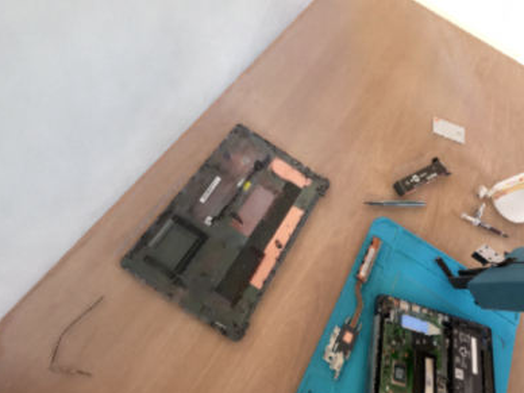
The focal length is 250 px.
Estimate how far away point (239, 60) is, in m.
0.55
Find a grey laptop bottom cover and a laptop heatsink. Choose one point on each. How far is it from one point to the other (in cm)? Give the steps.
Grey laptop bottom cover: pixel (228, 264), depth: about 44.6 cm
Laptop heatsink: pixel (349, 331), depth: about 44.1 cm
Offset in the image plane: about 24.1 cm
Depth offset = 44.6 - 44.1 = 0.5 cm
Total distance = sqrt(offset in the image plane^2 + depth offset^2) = sqrt(24.1^2 + 0.5^2) = 24.1 cm
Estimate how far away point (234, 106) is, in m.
0.56
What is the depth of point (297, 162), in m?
0.54
